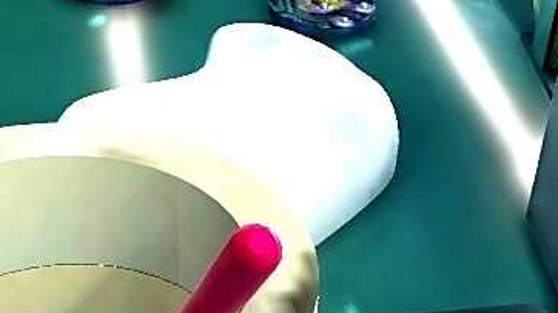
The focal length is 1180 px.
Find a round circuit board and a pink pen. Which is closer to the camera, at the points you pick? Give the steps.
Round circuit board: pixel (339, 13), depth ≈ 43.6 cm
Pink pen: pixel (224, 287), depth ≈ 18.5 cm
Depths: 18.5 < 43.6
Closer: pink pen
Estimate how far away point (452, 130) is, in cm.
38.9
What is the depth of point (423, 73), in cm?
41.7
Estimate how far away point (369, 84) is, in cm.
36.1
